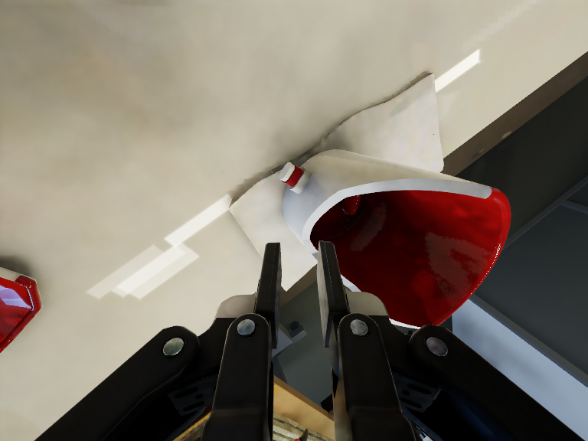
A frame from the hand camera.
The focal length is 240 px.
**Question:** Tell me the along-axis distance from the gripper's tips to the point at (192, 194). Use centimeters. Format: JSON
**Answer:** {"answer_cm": 6.0}

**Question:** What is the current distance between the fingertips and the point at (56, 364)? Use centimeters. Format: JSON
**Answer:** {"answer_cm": 21.1}

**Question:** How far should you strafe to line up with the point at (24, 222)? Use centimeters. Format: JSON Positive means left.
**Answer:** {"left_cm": 14.9}

